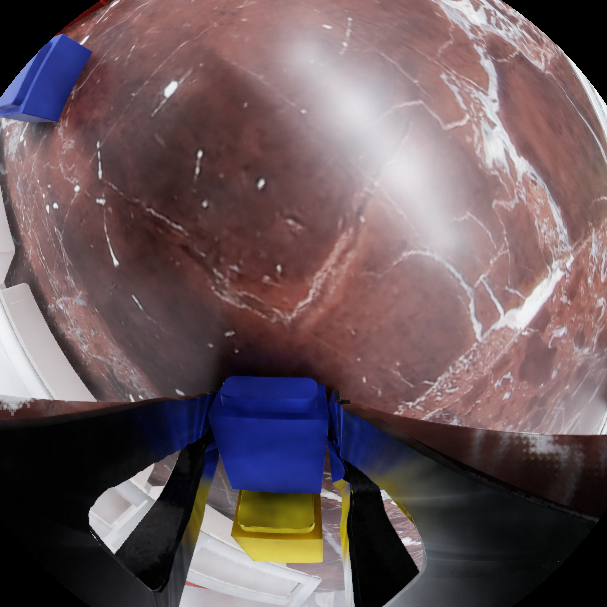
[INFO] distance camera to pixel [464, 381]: 7.6 centimeters
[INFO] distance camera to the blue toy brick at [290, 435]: 6.1 centimeters
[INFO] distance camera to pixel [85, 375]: 7.7 centimeters
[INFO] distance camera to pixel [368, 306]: 6.7 centimeters
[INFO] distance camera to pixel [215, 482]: 9.4 centimeters
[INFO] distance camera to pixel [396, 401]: 7.8 centimeters
